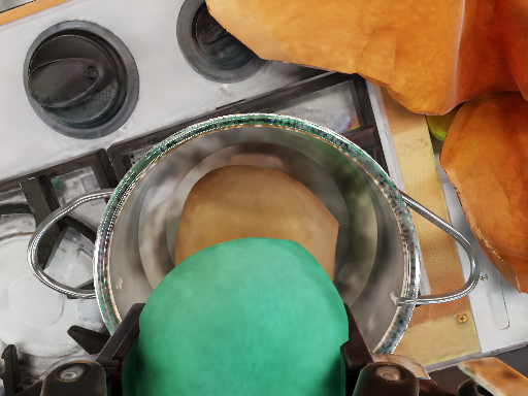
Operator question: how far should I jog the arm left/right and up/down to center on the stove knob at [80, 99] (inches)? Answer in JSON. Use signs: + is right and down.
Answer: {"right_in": -3.3, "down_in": -2.8}
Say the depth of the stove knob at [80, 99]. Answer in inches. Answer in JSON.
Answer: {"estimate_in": 9.0}
